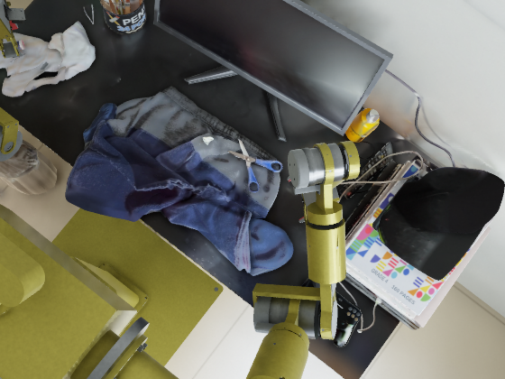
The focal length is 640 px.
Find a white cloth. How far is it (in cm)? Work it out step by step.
Pixel: (73, 60)
Edges: (32, 36), (49, 83)
Size in pixels = sqrt((49 - 32)^2 + (83 - 36)^2) = 50 px
Physical size ≈ 12.6 cm
Distance from the camera = focal length * physical size / size in pixels = 640 * 12.6 / 50 = 161.3 cm
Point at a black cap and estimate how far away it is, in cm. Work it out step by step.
Pixel: (454, 198)
Edges: (401, 188), (498, 209)
Size in pixels = sqrt((498 - 401)^2 + (209 - 188)^2) = 99 px
Physical size ≈ 21.3 cm
Distance from the camera = focal length * physical size / size in pixels = 640 * 21.3 / 99 = 137.7 cm
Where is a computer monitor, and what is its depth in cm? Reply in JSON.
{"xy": [259, 49], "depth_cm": 136.1}
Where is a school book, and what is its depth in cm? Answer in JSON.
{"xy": [369, 283], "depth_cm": 141.1}
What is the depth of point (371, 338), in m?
1.480
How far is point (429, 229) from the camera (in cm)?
139.4
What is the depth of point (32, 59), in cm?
153.4
